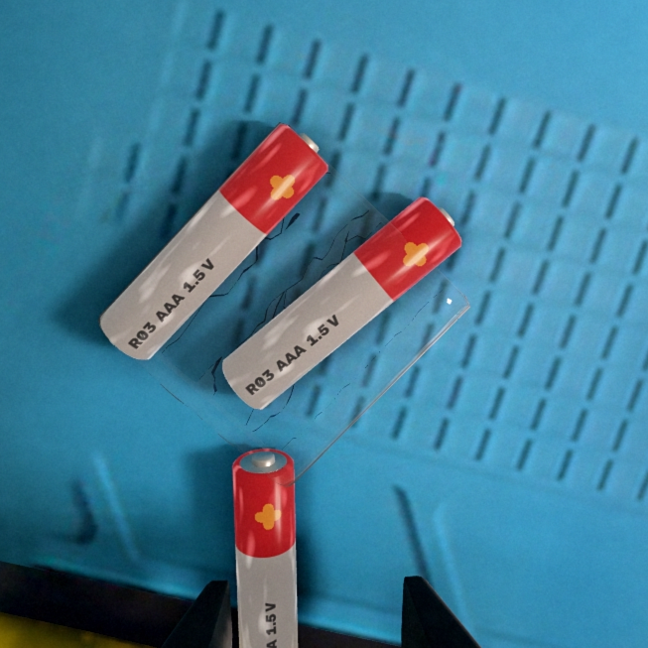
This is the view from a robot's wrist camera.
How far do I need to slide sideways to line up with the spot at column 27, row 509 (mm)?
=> 51 mm to the left
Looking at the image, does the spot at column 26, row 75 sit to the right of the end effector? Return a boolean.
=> false
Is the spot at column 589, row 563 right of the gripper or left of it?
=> right
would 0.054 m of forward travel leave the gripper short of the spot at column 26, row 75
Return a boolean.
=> false
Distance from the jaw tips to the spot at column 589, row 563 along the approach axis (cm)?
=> roughly 1.4 cm
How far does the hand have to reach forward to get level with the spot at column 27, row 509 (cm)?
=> roughly 1.5 cm
